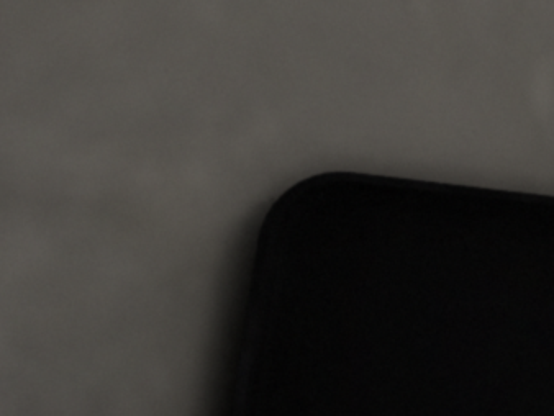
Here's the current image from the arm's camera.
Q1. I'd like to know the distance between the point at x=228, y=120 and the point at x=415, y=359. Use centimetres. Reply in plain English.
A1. Straight-line distance, the point at x=228, y=120 to the point at x=415, y=359: 11.5 centimetres.

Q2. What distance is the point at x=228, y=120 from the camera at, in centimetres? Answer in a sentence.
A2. The range from the camera to the point at x=228, y=120 is 28.5 centimetres.

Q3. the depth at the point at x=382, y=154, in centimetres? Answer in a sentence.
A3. From the lens, the point at x=382, y=154 is about 27.8 centimetres away.

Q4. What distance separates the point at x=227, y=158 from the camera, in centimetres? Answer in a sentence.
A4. The z-distance from the camera to the point at x=227, y=158 is 28.0 centimetres.

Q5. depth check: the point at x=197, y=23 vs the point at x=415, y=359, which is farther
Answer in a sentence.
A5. Seen from the camera, of the point at x=197, y=23 and the point at x=415, y=359 the further one is the point at x=197, y=23.

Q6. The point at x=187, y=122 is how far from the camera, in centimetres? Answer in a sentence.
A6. The photo places the point at x=187, y=122 at a depth of 28.5 centimetres.

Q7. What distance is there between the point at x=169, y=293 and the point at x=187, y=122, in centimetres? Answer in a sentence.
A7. The distance from the point at x=169, y=293 to the point at x=187, y=122 is 6.6 centimetres.

